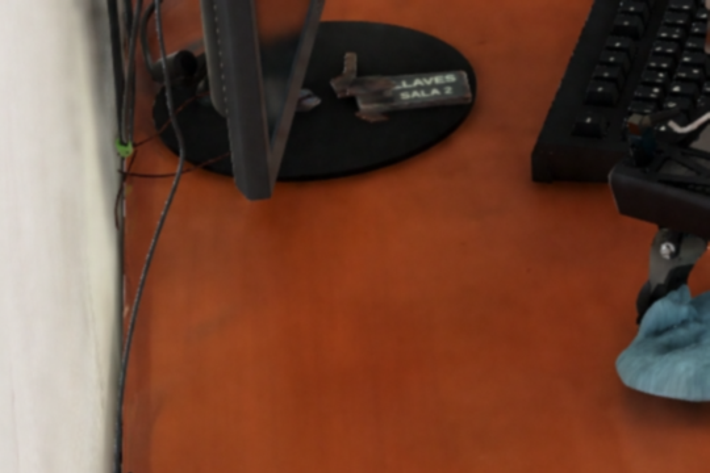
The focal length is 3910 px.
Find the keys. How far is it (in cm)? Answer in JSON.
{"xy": [372, 107], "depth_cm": 238.5}
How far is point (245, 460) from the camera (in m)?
2.10
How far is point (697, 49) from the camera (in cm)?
236.3
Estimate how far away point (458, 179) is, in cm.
232.6
